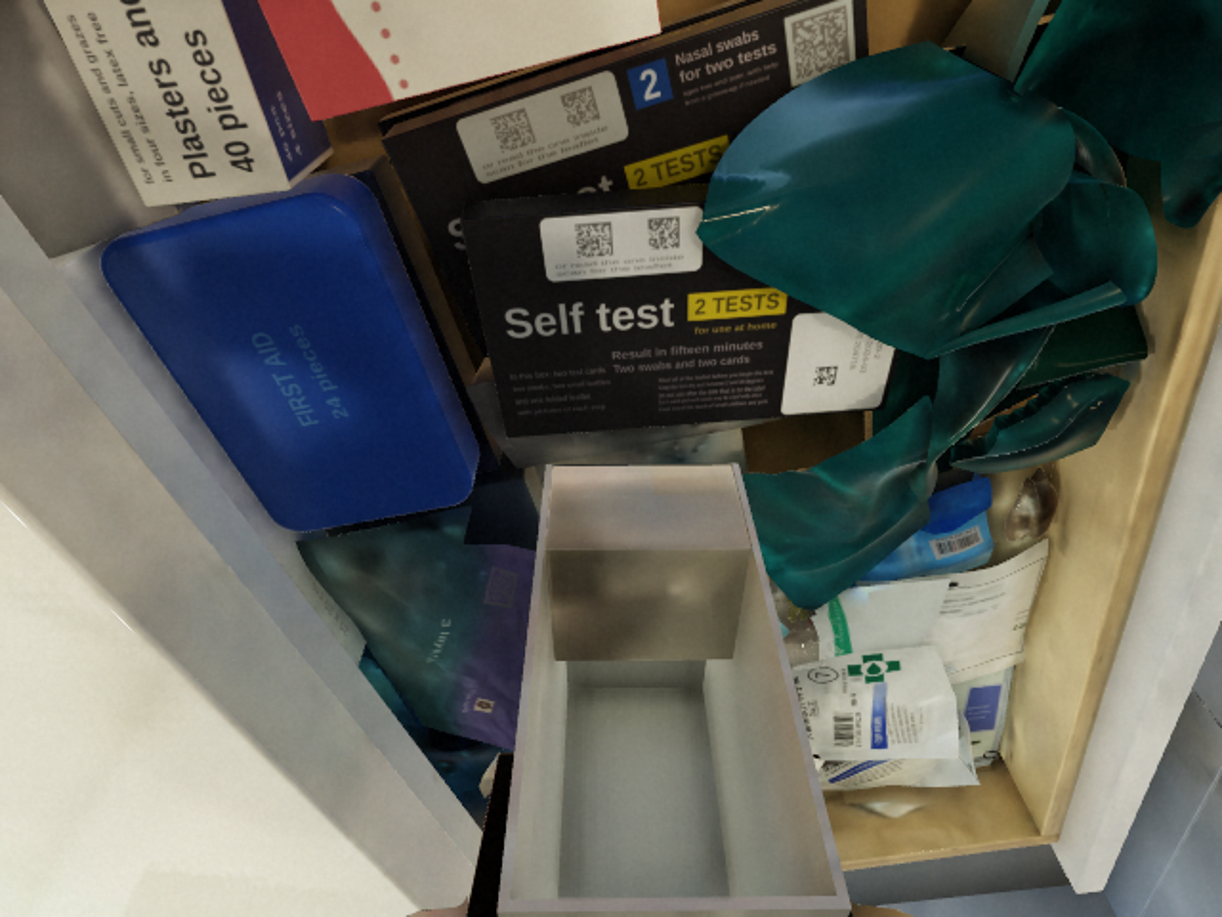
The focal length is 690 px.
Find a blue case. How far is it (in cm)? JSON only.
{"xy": [287, 405], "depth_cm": 30.7}
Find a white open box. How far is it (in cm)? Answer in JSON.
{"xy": [636, 747], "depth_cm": 16.2}
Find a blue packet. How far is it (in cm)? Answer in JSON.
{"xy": [944, 518], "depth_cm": 39.1}
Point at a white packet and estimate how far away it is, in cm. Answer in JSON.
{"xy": [980, 623], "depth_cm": 43.5}
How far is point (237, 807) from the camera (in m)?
0.244
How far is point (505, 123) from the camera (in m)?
0.259
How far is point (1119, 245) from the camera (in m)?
0.256
